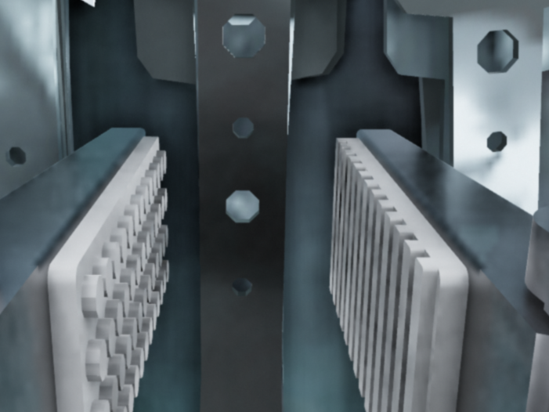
Depth to the spot at column 241, row 305, please.
About 11.0 centimetres.
depth of the spot at column 273, row 333 relative to the spot at column 349, row 259, how much more
About 2.2 centimetres.
How far back from the lens is the spot at column 151, row 147?
About 9.5 centimetres.
What is the depth value of the spot at column 406, row 155?
About 8.7 centimetres.
Camera-to-spot at column 364, row 291 range?
About 7.8 centimetres.
